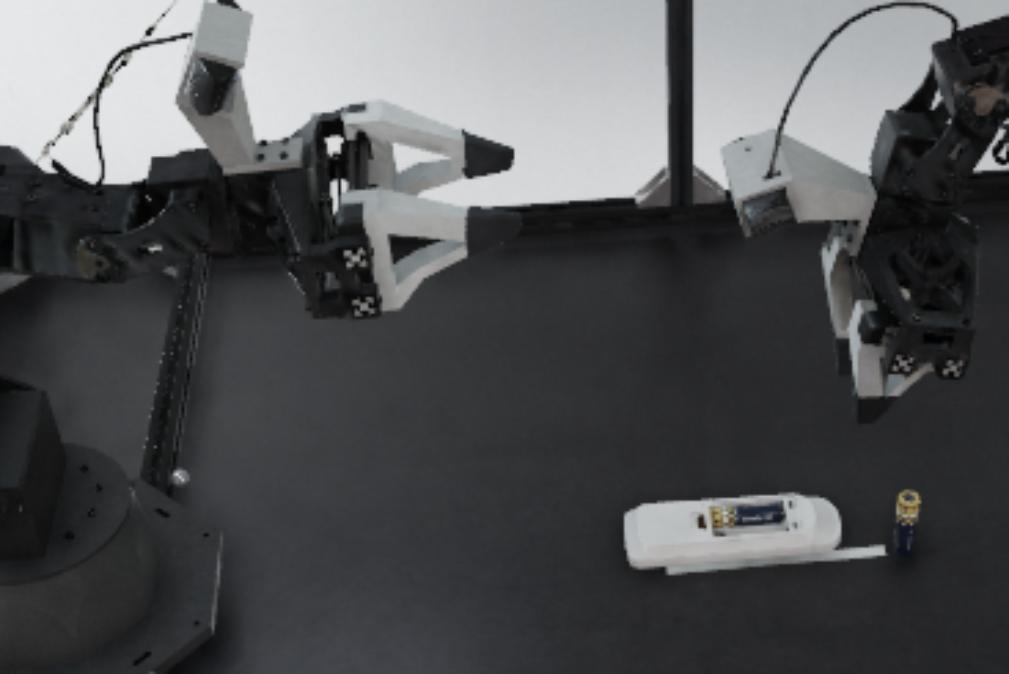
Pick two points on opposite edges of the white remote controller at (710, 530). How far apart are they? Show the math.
Actual size ≈ 14.8 cm
Opposite edges: (624, 538), (841, 520)
Apparent size = √((841 − 624)² + (538 − 520)²) = 218 px
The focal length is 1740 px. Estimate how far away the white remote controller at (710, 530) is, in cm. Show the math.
Distance from the camera = focal length × actual size / apparent size = 1740 × 14.8 / 218 = 118.1 cm
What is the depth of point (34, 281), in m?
1.442
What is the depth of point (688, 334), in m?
1.368
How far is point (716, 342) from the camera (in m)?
1.360
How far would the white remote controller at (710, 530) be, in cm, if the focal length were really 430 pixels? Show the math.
Distance from the camera = focal length × actual size / apparent size = 430 × 14.8 / 218 = 29.2 cm
